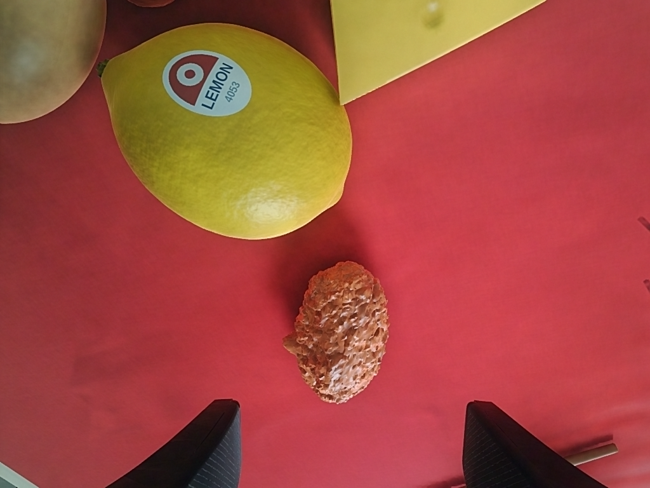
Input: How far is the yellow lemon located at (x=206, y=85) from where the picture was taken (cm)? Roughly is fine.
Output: Approximately 10 cm.
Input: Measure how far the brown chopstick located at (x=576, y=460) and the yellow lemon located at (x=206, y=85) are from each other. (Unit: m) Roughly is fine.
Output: Approximately 0.27 m.
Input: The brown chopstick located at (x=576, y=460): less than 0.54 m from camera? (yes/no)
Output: yes
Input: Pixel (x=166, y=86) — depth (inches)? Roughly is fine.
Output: About 4 in.
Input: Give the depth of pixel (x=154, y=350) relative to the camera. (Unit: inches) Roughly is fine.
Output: Somewhere near 9 in.
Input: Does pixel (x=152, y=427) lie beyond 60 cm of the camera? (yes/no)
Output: no
